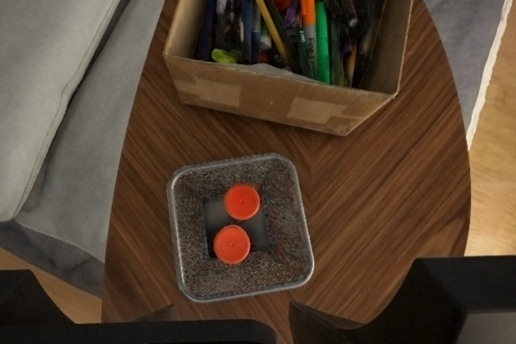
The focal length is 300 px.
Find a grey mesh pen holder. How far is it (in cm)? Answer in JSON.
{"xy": [261, 242], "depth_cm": 32.6}
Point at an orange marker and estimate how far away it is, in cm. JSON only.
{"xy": [307, 12], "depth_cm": 31.7}
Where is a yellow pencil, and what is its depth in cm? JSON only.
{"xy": [280, 46], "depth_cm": 32.0}
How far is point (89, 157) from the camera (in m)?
0.656
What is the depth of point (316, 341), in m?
0.106
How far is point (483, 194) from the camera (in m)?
1.276
